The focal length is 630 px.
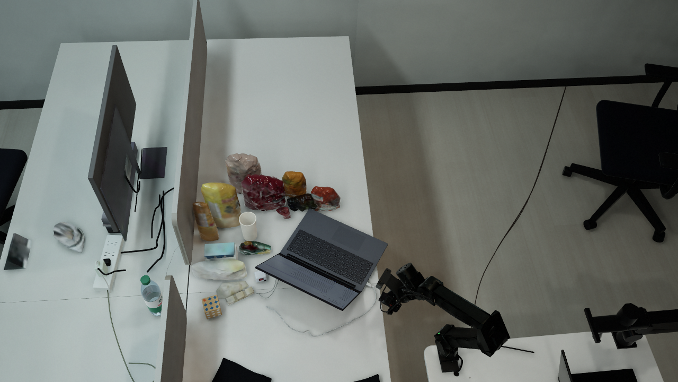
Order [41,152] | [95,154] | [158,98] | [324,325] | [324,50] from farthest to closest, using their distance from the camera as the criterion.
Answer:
[324,50] → [158,98] → [41,152] → [324,325] → [95,154]

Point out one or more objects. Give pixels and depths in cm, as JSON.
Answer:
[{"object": "white bag", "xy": [224, 270], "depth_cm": 230.1}, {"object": "laptop", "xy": [315, 270], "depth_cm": 236.6}, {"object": "red snack bag", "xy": [260, 190], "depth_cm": 242.5}, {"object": "chair", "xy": [627, 141], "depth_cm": 314.7}, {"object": "monitor", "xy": [109, 154], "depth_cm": 217.5}, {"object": "orange-brown snack package", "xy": [202, 222], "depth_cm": 233.1}]

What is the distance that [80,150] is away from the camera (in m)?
2.690

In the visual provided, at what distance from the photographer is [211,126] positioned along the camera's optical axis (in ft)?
9.167

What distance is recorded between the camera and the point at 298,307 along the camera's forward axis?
228.8 centimetres

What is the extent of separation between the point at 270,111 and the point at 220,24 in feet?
2.918

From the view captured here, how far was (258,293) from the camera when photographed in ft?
7.606

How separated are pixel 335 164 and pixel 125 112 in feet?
2.863

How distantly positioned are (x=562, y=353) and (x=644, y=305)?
4.936 feet

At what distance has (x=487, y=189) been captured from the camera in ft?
11.712

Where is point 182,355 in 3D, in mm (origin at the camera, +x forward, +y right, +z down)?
(2114, -527, 552)

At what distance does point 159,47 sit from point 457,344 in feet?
6.684

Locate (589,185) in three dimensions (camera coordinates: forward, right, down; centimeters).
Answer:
(361.0, 144.1, -3.2)

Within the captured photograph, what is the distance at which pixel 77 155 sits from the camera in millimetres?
2673

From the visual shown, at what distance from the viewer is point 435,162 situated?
3.675 metres

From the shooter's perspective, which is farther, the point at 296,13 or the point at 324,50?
the point at 296,13

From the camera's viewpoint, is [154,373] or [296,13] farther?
[296,13]

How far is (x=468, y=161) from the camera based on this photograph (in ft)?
12.098
